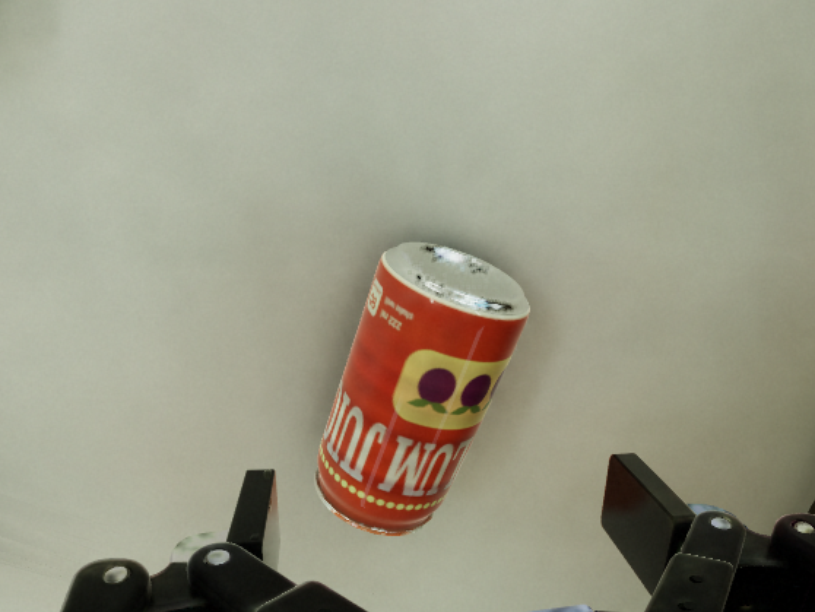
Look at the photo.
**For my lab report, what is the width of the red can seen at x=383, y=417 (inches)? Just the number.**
2.1

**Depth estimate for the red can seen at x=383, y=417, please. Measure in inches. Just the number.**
8.9

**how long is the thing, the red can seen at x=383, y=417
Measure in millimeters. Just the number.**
114

